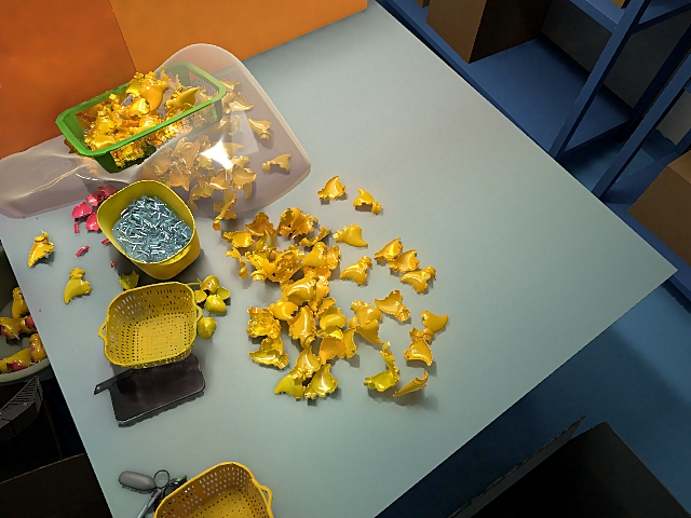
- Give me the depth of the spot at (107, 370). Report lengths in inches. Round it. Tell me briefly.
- I'd say 39 inches.
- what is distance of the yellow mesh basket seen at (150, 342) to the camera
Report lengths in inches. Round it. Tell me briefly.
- About 40 inches from the camera.
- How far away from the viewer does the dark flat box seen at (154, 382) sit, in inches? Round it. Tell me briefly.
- Around 38 inches.
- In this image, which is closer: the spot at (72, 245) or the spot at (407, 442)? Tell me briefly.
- The spot at (407, 442) is nearer the lens.
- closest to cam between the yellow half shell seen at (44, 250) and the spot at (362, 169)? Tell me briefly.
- It looks like the yellow half shell seen at (44, 250) is nearer.
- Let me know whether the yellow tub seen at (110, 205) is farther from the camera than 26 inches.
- Yes.
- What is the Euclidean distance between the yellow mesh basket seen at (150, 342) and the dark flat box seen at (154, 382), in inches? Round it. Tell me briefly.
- Approximately 3 inches.
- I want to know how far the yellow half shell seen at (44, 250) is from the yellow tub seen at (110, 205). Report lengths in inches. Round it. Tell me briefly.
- About 7 inches, straight-line.
